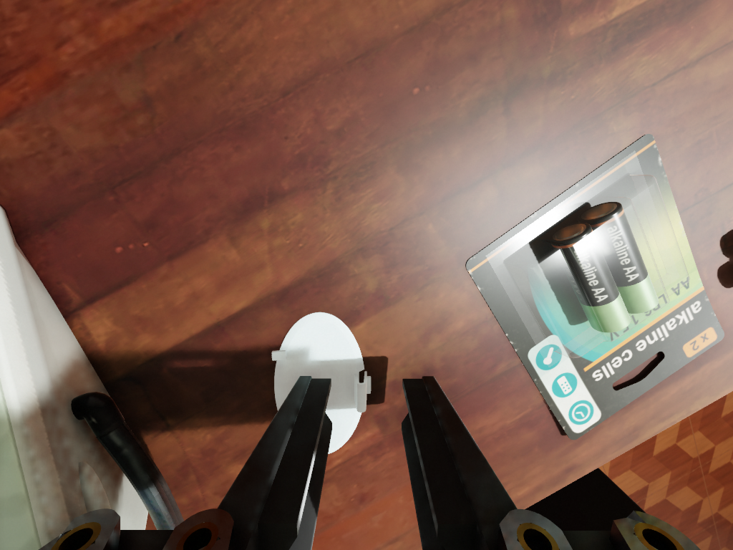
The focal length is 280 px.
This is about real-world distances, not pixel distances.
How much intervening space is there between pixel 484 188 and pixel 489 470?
0.09 m

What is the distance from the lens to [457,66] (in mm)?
101

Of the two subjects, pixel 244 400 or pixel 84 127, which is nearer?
pixel 84 127

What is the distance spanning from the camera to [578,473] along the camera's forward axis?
6.09 inches

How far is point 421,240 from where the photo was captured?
4.47 inches

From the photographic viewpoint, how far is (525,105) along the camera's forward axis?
0.11 meters

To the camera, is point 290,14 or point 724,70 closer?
point 290,14

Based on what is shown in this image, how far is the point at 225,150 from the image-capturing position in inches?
3.82

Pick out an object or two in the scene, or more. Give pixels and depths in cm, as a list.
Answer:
- air tube (127, 446): 8.9 cm
- black hose plug (103, 421): 8.6 cm

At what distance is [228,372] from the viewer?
0.377ft

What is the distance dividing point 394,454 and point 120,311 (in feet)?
0.43

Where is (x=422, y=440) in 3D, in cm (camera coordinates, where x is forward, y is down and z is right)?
(7.5, 4.4, 1.5)

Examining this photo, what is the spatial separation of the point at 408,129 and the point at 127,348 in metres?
0.13

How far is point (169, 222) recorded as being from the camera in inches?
3.92

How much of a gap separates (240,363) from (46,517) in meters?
0.06

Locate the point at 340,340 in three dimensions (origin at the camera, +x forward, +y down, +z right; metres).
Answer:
(0.117, 0.027, -0.011)

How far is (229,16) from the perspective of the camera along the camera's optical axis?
8.9 centimetres
